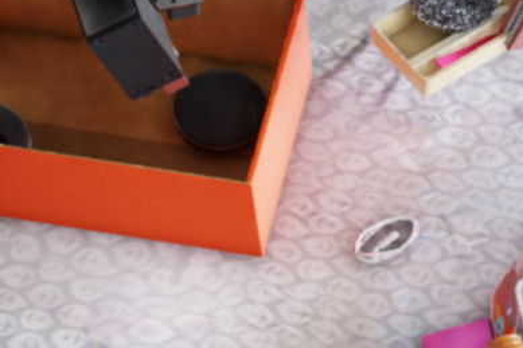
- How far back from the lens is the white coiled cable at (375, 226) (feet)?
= 6.3
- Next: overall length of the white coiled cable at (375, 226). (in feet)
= 0.2
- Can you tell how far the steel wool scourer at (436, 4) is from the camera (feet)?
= 6.1
